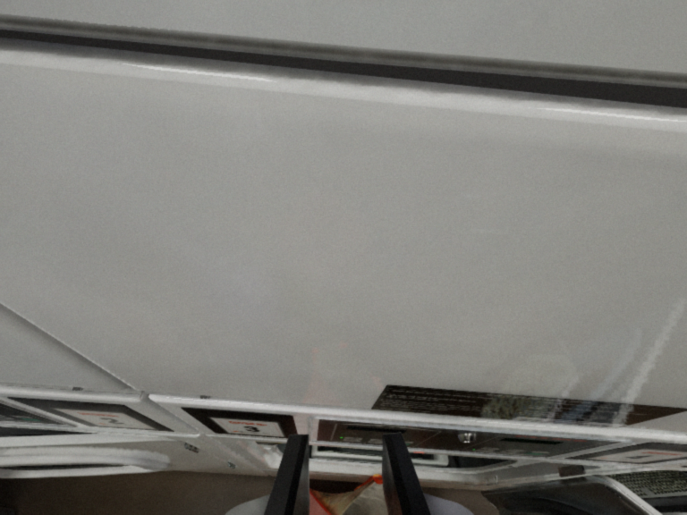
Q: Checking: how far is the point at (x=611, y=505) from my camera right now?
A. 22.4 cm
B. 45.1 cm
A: B. 45.1 cm
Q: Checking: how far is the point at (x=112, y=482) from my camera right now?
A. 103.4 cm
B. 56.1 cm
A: A. 103.4 cm
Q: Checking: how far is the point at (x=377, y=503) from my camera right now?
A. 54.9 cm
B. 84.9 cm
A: B. 84.9 cm
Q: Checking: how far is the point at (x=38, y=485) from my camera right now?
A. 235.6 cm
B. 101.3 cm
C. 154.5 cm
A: B. 101.3 cm
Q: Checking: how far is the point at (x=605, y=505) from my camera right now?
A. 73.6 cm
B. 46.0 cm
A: B. 46.0 cm
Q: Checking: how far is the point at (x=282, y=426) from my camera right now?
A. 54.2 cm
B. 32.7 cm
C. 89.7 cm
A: B. 32.7 cm
